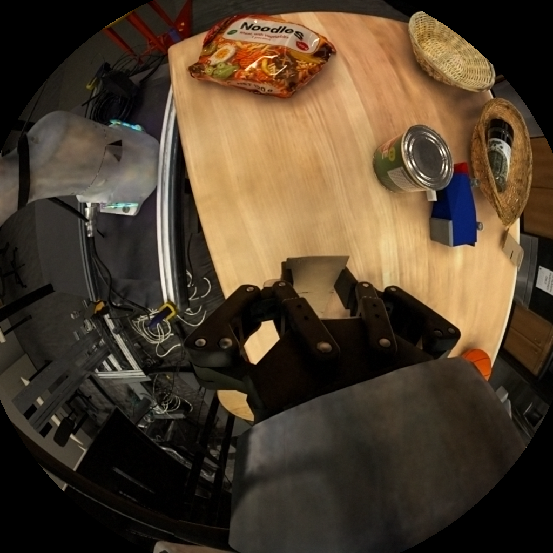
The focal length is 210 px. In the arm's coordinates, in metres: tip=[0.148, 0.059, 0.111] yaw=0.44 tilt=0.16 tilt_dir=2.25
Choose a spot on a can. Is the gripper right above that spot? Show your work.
Can: pixel (416, 163)
Spot straight below the gripper: (302, 253)
Gap right in the image ≈ 0.099 m
Gap up in the image ≈ 0.107 m
Image right, in the arm's axes = (cos(yaw), sin(yaw)) = (cos(0.44), sin(0.44)) = (0.905, 0.426)
Image up, in the arm's axes = (-sin(yaw), cos(yaw)) = (-0.426, 0.905)
Move = gap right * image right + gap up * image up = 0.099 * (0.905, 0.426) + 0.107 * (-0.426, 0.905) = (0.044, 0.139) m
New position = tip + move = (0.148, 0.059) + (0.044, 0.139) = (0.192, 0.198) m
Distance to move = sqrt(0.044^2 + 0.139^2) = 0.146 m
Lined up (within 0.02 m)? 0.146 >= 0.02, so no
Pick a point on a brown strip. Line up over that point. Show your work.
Brown strip: pixel (509, 242)
Spot straight below the gripper: (302, 253)
Gap right in the image ≈ 0.422 m
Gap up in the image ≈ 0.053 m
Image right, in the arm's axes = (cos(yaw), sin(yaw)) = (cos(0.44), sin(0.44)) = (0.905, 0.426)
Image up, in the arm's axes = (-sin(yaw), cos(yaw)) = (-0.426, 0.905)
Move = gap right * image right + gap up * image up = 0.422 * (0.905, 0.426) + 0.053 * (-0.426, 0.905) = (0.359, 0.228) m
New position = tip + move = (0.148, 0.059) + (0.359, 0.228) = (0.507, 0.287) m
Distance to move = sqrt(0.359^2 + 0.228^2) = 0.425 m
Lined up before moving (within 0.02 m)? 0.425 >= 0.02, so no
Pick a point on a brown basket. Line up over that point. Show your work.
Brown basket: pixel (477, 162)
Spot straight below the gripper: (302, 253)
Gap right in the image ≈ 0.245 m
Gap up in the image ≈ 0.154 m
Image right, in the arm's axes = (cos(yaw), sin(yaw)) = (cos(0.44), sin(0.44)) = (0.905, 0.426)
Image up, in the arm's axes = (-sin(yaw), cos(yaw)) = (-0.426, 0.905)
Move = gap right * image right + gap up * image up = 0.245 * (0.905, 0.426) + 0.154 * (-0.426, 0.905) = (0.156, 0.244) m
New position = tip + move = (0.148, 0.059) + (0.156, 0.244) = (0.304, 0.303) m
Distance to move = sqrt(0.156^2 + 0.244^2) = 0.290 m
Lined up before moving (within 0.02 m)? 0.290 >= 0.02, so no
